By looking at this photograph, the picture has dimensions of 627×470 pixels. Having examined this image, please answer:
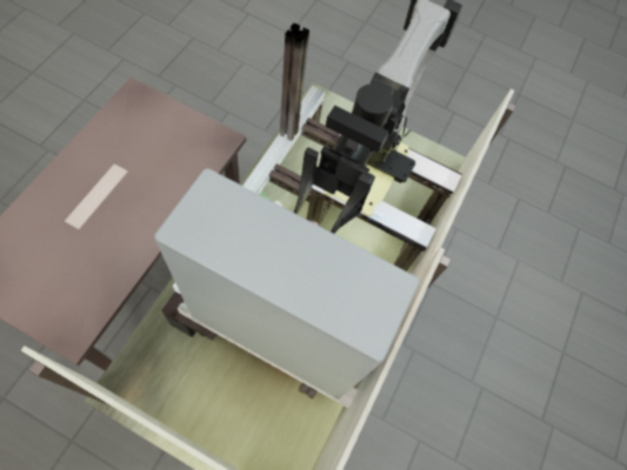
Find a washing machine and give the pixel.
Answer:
[239,244]

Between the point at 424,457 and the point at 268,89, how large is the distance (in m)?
1.810

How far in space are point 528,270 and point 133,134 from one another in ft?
5.712

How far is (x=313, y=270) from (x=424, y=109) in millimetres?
2060

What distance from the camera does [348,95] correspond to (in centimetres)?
260.1

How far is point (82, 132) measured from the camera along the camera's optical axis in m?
1.516

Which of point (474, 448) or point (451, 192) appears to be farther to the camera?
point (474, 448)

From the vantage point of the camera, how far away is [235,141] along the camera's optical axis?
5.092 ft

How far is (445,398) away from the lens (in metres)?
2.019

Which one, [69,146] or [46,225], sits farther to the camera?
[69,146]

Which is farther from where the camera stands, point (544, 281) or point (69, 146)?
point (544, 281)

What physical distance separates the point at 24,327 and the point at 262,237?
2.775 ft

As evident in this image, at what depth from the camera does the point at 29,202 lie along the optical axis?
1.408 m

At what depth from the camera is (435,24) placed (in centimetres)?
91.2

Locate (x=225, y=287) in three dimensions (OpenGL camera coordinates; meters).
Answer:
(-0.136, -0.081, -0.789)

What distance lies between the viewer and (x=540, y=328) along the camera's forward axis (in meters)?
2.178

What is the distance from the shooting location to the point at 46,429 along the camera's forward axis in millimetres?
1845

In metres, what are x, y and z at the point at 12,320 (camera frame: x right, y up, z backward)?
(-0.748, -0.212, -1.275)
